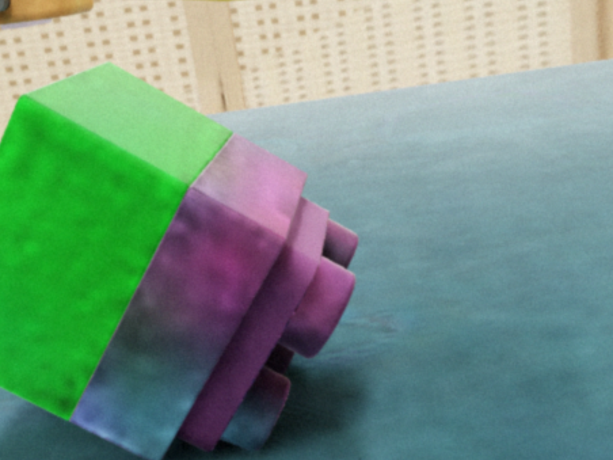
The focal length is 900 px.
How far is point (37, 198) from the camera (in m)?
0.18
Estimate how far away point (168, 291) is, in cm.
18.4
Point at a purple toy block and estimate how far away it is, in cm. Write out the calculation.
Location: (225, 270)
Edges: (145, 273), (310, 358)
Size in the image = √((310 - 145)² + (358 - 273)²) = 186 px
Real size ≈ 4.0 cm
Distance = focal length · real size / size in the image = 900 · 4.0 / 186 = 19.4 cm
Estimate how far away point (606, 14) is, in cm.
102.3
